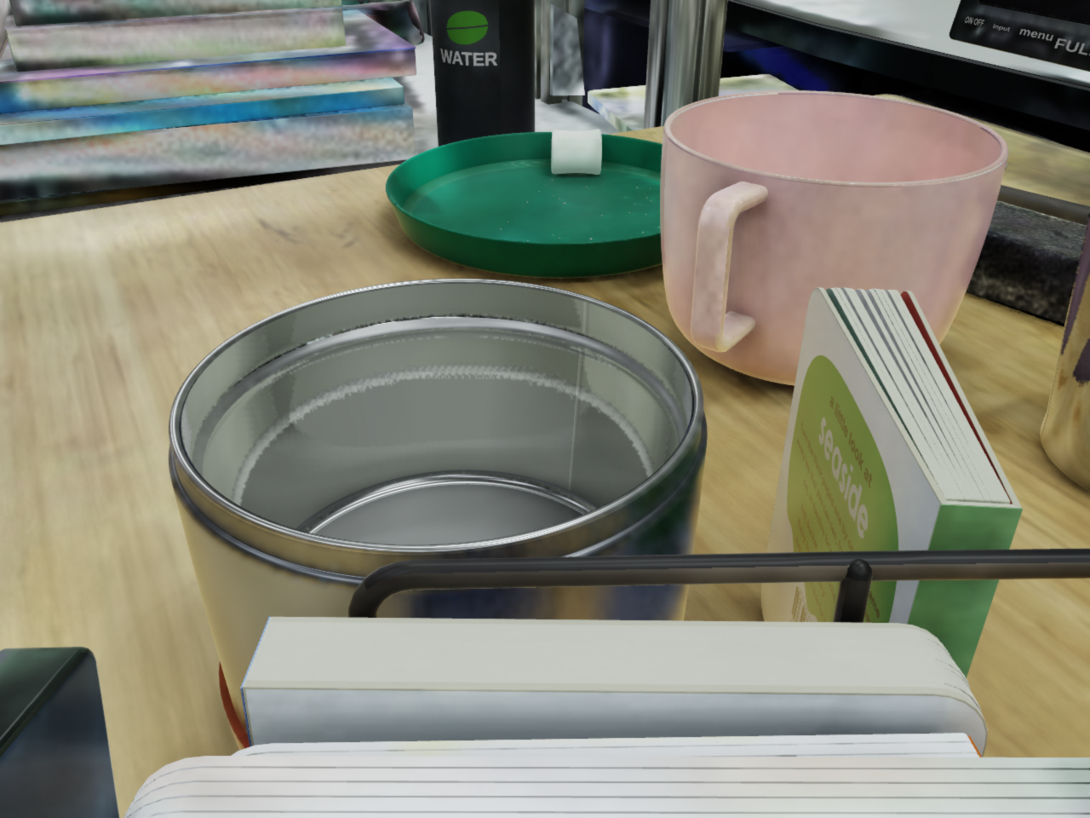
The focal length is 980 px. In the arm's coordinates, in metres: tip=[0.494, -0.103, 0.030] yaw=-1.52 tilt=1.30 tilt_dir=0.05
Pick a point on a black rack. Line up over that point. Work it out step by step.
Black rack: pixel (1032, 562)
Going straight down, the gripper lands at: (600, 785)
Gap right in the picture ≈ 0.058 m
Gap up in the picture ≈ 0.030 m
Picture right, in the arm's axes = (cos(yaw), sin(yaw)) = (cos(-1.52), sin(-1.52)) = (0.051, -0.999)
Picture up, in the arm's axes = (-sin(yaw), cos(yaw)) = (0.999, 0.051)
Move = gap right × picture right + gap up × picture up = 0.058 × (0.051, -0.999) + 0.030 × (0.999, 0.051) = (0.033, -0.056) m
Target = tip + move = (0.494, -0.103) + (0.033, -0.056) = (0.527, -0.159) m
Length of the move = √(0.033² + (-0.056)²) = 0.065 m
Lined up already (within 0.02 m)? 0.065 ≥ 0.02, so no
